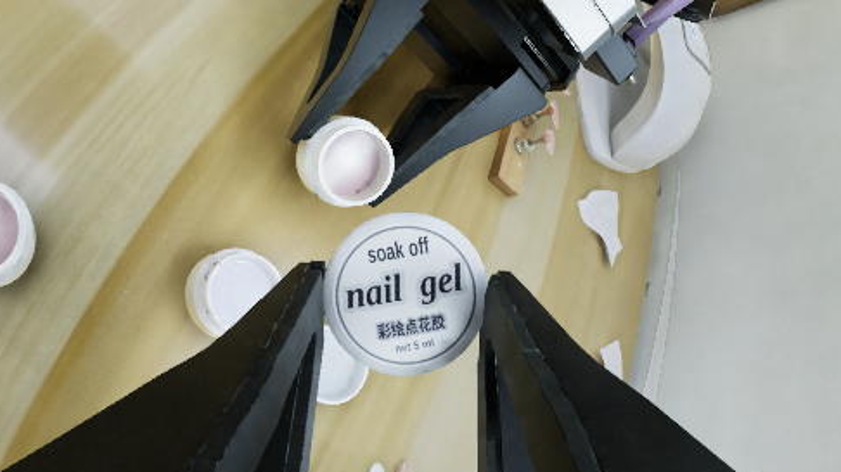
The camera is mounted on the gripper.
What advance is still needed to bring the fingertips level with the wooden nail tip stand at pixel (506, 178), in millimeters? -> 171 mm
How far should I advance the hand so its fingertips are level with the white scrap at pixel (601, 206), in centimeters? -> 22.6 cm
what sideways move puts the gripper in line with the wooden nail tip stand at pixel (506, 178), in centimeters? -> right by 5.4 cm
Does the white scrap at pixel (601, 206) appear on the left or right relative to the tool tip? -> right
